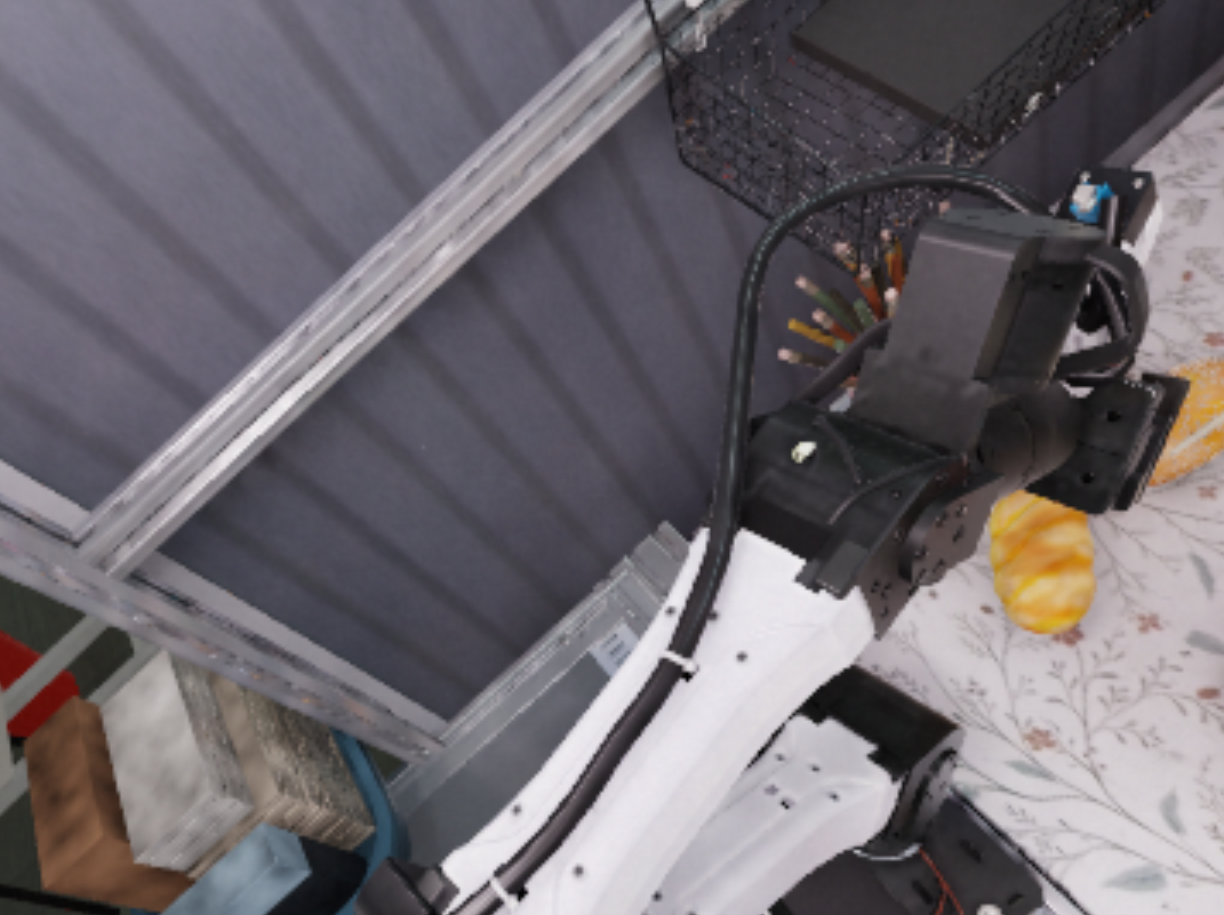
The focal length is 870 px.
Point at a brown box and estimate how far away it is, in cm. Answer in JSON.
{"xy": [101, 844], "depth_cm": 65.0}
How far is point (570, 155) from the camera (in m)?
0.487
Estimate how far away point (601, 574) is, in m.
0.784
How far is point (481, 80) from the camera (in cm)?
46.7
